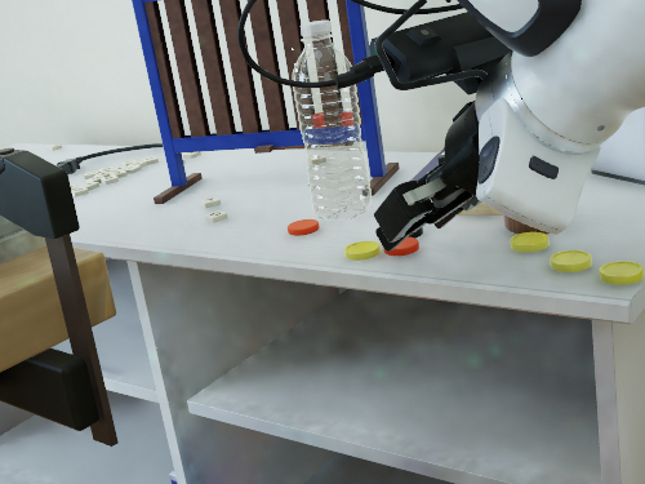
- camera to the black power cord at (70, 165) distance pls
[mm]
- about 1323 mm
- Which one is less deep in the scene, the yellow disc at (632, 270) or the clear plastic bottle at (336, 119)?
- the yellow disc
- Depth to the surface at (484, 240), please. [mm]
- about 812 mm
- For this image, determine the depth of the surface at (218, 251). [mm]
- about 898 mm
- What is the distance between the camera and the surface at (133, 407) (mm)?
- about 1552 mm
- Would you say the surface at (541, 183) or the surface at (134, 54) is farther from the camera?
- the surface at (134, 54)
